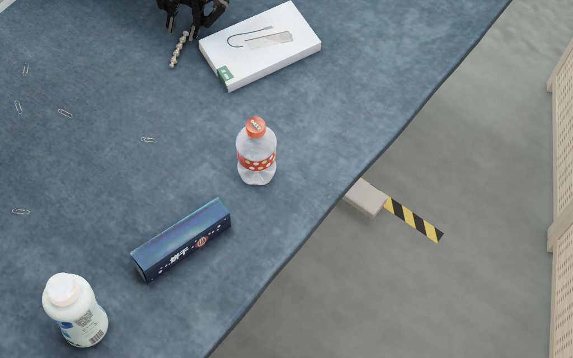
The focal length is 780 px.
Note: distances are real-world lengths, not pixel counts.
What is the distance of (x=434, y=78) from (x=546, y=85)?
39.26 inches

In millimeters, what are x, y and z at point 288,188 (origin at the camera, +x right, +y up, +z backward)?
(3, -16, -1278)

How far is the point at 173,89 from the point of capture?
4.461 ft

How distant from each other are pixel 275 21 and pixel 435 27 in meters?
0.296

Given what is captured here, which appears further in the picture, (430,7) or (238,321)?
(430,7)

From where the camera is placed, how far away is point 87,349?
45.26 inches

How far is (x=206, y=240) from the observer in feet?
3.991

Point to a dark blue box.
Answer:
(146, 255)

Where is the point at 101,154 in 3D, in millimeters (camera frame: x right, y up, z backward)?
(-308, 40, -1298)

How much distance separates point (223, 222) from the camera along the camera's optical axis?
1208 millimetres

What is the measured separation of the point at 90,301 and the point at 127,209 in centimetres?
23.6

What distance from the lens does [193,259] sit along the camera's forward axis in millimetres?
1217

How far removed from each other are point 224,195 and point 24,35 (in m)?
0.486

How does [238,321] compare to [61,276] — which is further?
[238,321]

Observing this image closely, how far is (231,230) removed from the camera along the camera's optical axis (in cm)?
124.1

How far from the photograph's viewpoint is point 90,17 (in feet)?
4.680

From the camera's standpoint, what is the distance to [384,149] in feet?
4.351

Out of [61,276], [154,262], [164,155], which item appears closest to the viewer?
[61,276]

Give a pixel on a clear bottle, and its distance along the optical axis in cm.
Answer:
[256,154], 118.1 cm
